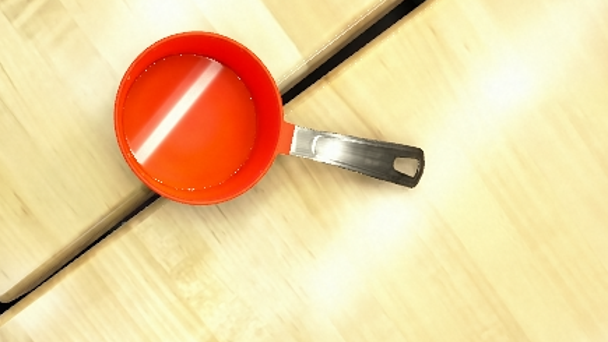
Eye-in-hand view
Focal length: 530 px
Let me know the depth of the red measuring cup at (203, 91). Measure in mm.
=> 258 mm
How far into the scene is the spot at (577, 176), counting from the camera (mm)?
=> 287 mm
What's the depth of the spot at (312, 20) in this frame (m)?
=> 0.275 m
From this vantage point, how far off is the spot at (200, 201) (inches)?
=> 8.9 in
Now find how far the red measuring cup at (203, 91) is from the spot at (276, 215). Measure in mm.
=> 72 mm
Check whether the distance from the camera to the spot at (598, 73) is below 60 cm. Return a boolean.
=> true
